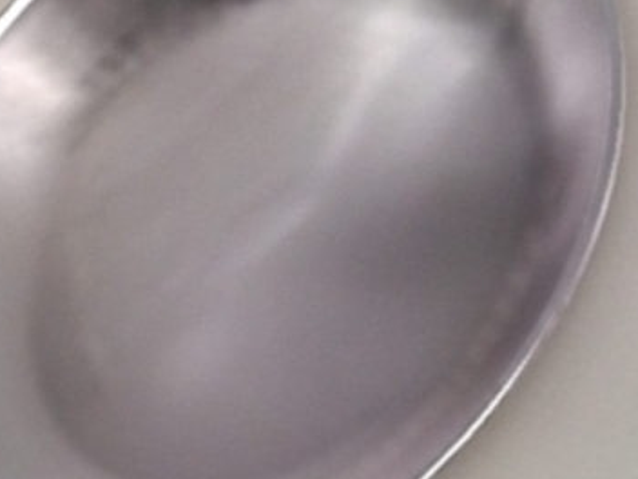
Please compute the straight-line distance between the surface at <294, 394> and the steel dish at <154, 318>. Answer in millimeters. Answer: It's about 47 mm.
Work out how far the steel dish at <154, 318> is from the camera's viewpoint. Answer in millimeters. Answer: About 481 mm from the camera.
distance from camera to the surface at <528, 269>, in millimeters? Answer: 428 mm, roughly.
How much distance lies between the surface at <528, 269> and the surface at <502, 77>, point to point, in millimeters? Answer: roughly 52 mm
